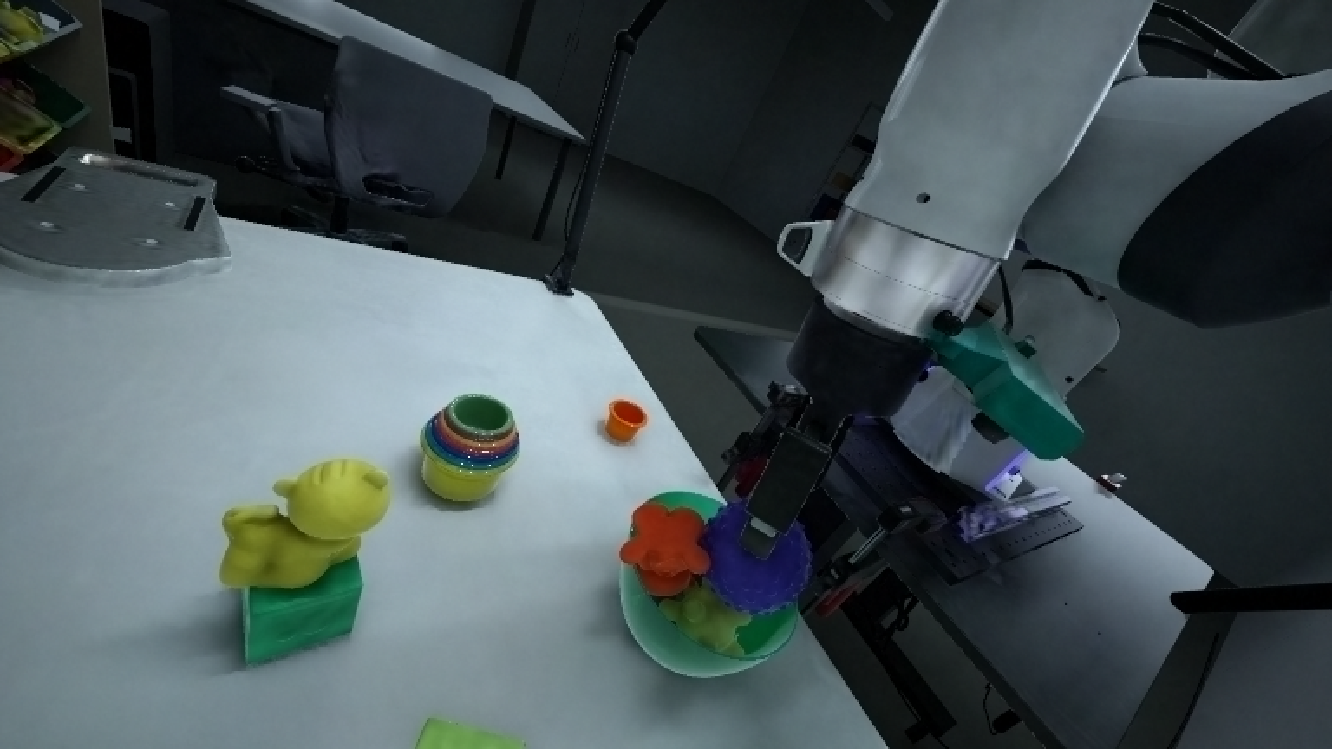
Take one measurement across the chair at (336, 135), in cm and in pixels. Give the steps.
Physical span ≈ 70.6 cm
Edge pixels: (250, 118), (478, 165)
Span in pixels = √((478 − 250)² + (165 − 118)²) = 233 px
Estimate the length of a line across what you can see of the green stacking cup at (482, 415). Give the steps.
Physical span ≈ 5.4 cm
Edge pixels: (447, 415), (512, 415)
Span in pixels = 512 − 447 = 65 px
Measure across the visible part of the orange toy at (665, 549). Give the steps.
Physical span ≈ 7.3 cm
Edge pixels: (665, 506), (665, 595)
Span in pixels = 595 − 506 = 89 px
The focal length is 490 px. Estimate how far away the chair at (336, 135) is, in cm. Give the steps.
Depth = focal length × physical span ÷ span in pixels = 490 × 70.6 ÷ 233 = 148.5 cm
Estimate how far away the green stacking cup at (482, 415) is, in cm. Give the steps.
Depth = focal length × physical span ÷ span in pixels = 490 × 5.4 ÷ 65 = 40.7 cm
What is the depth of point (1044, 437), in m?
0.217
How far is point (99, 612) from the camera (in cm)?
27.6
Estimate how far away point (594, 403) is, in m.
0.651
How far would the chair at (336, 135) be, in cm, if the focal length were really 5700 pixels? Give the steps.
Depth = focal length × physical span ÷ span in pixels = 5700 × 70.6 ÷ 233 = 1727.1 cm
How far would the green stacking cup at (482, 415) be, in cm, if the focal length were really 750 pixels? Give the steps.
Depth = focal length × physical span ÷ span in pixels = 750 × 5.4 ÷ 65 = 62.3 cm
